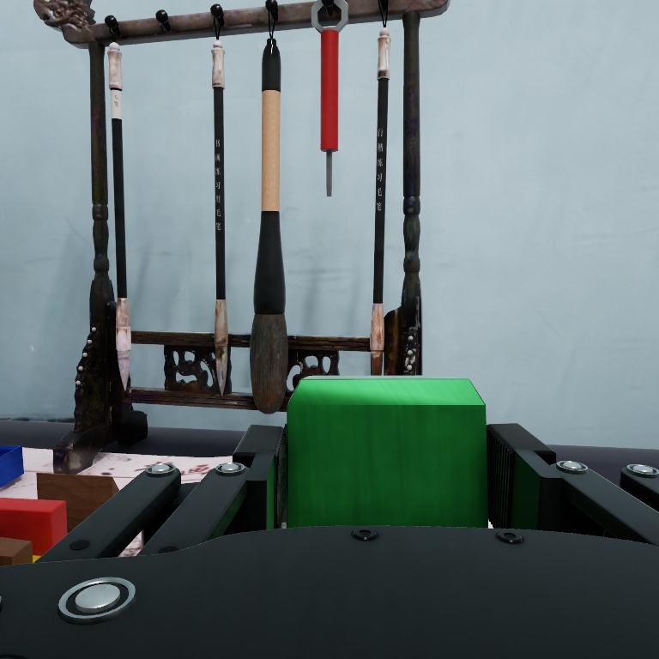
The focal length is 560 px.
How much is the distance from the large thick brush at (273,339) to the point at (441,338)? Reply in plain English.
Straight-line distance, the large thick brush at (273,339) to the point at (441,338): 20.8 cm.

From the camera, how far is the point at (111,396)? Answer in a sentence.
The distance from the camera to the point at (111,396) is 46.5 cm.

How far off is the thin black brush at (384,68) from whoever took this picture? Answer in a sentence.
From where the picture was taken, the thin black brush at (384,68) is about 38.2 cm away.

